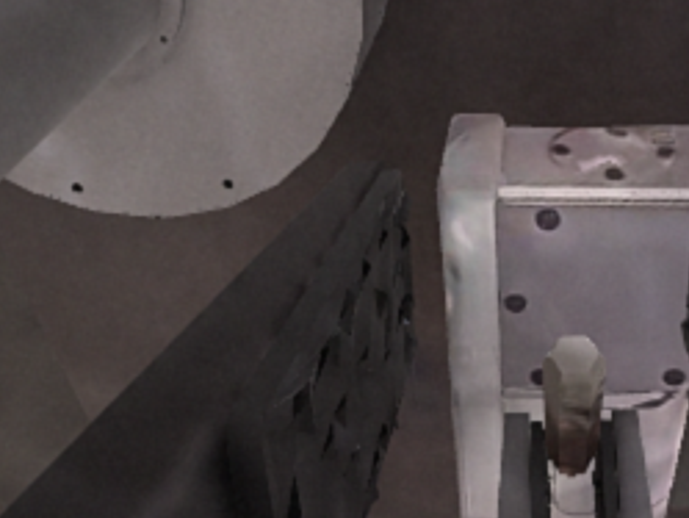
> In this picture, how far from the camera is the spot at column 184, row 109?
869 mm.
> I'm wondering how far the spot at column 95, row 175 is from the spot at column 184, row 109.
134 mm.
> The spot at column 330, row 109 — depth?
835 mm.
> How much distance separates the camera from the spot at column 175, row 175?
915 mm.
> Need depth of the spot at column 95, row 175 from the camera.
935 mm.
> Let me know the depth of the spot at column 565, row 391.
104 mm.
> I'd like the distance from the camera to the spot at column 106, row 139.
907 mm.
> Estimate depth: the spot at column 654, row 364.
287 mm.
